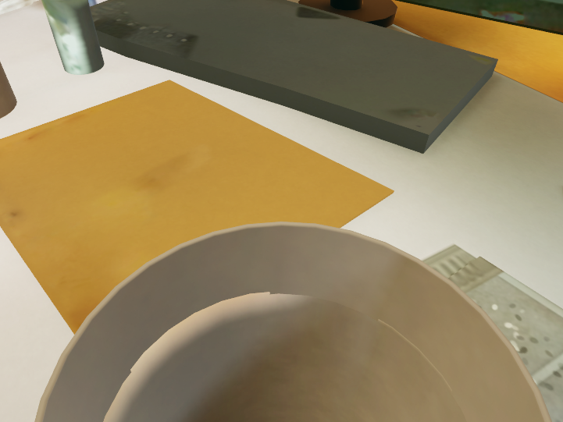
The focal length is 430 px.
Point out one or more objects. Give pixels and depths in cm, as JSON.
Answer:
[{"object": "green cylindrical container", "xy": [83, 58], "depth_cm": 39.7}]

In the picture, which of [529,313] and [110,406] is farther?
[529,313]

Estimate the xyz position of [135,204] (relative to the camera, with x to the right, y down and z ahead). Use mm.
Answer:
(-93, -4, 271)

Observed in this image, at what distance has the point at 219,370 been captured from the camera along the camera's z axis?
0.092 metres

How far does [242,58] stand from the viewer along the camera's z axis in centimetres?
40.0

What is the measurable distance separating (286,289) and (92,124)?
312mm

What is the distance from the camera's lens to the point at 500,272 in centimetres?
24.0

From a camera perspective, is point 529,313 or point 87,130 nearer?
point 529,313

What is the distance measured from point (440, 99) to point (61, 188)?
0.292m

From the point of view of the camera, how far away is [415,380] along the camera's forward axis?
7.5 cm

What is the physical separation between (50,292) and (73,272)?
1.6 cm

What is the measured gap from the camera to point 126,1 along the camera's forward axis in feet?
1.679

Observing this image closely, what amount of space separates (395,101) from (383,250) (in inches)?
12.06

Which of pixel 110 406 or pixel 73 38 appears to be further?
pixel 73 38

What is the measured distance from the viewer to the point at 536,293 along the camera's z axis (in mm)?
230

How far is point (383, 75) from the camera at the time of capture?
0.382 metres

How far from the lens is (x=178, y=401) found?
87 mm

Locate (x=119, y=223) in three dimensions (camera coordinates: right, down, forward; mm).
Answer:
(-98, 8, 258)
